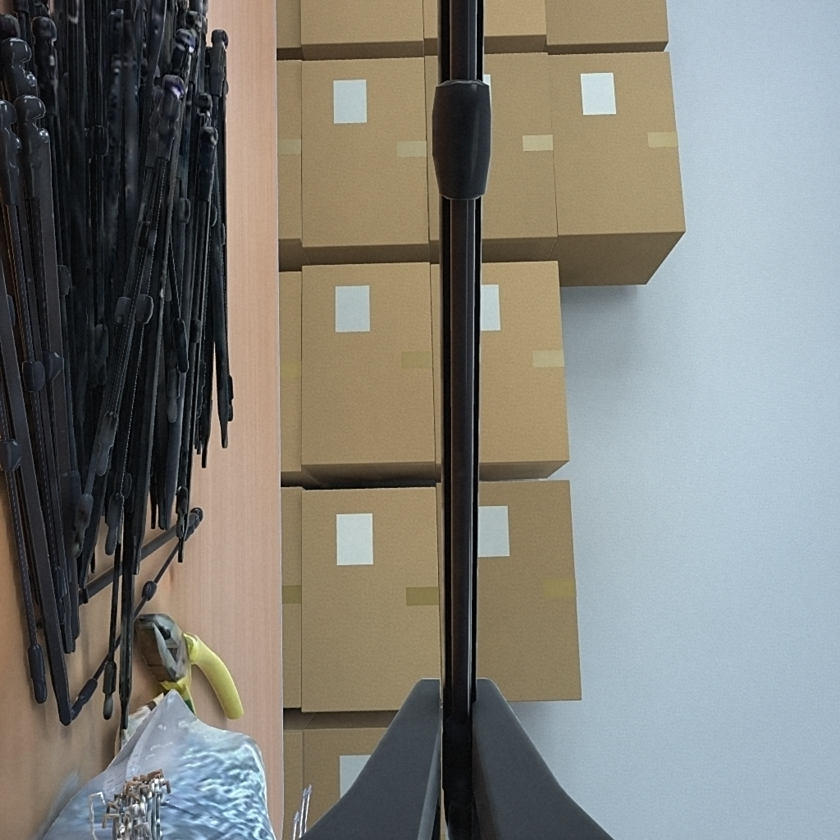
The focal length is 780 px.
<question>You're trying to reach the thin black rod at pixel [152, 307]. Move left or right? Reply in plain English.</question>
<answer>Left, I think.</answer>
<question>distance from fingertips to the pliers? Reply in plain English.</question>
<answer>Around 11.8 inches to the pliers.</answer>
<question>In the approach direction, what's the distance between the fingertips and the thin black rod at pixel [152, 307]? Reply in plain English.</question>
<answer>7.7 inches from the fingertips.</answer>
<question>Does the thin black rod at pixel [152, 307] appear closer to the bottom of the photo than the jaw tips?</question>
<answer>No.</answer>
